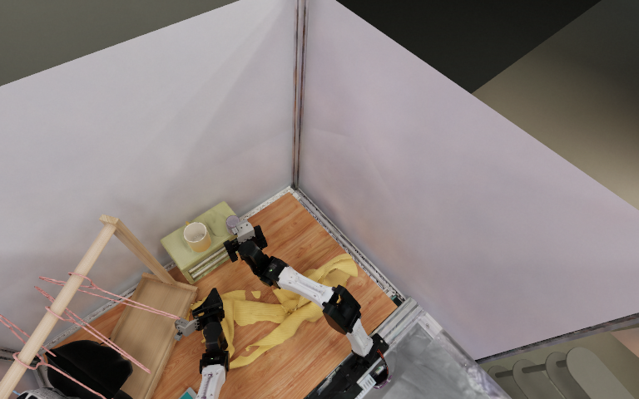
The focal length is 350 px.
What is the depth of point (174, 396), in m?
1.186
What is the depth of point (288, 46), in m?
1.055
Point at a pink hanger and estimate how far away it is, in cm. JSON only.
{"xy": [141, 366], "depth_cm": 92.1}
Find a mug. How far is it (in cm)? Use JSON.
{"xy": [196, 237], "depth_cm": 130.0}
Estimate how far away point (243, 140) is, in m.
1.239
